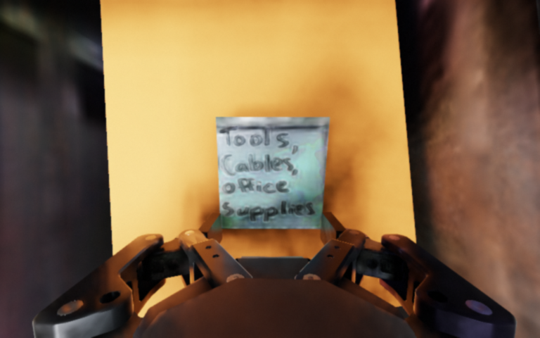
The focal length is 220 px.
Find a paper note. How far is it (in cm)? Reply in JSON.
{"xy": [292, 182], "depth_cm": 15.6}
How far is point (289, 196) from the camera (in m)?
0.158
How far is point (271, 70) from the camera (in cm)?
18.5
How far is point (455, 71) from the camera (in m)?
0.150
